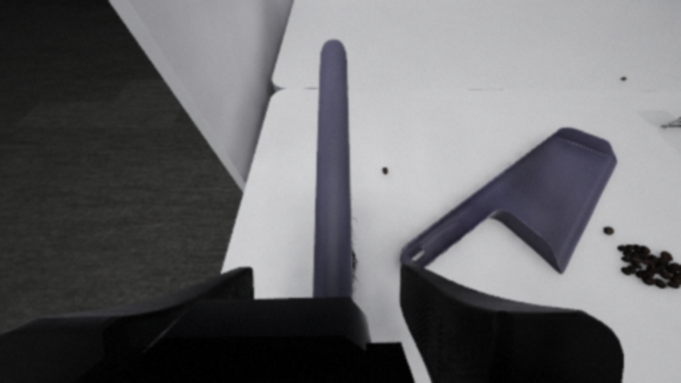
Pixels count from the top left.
gap fingertips the purple grey brush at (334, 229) - 54mm
alignment offset from the gripper axis to the surface at (162, 45) - 150mm to the left, 165mm up
gripper lateral delta to the purple grey dustpan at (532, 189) - 261mm to the right
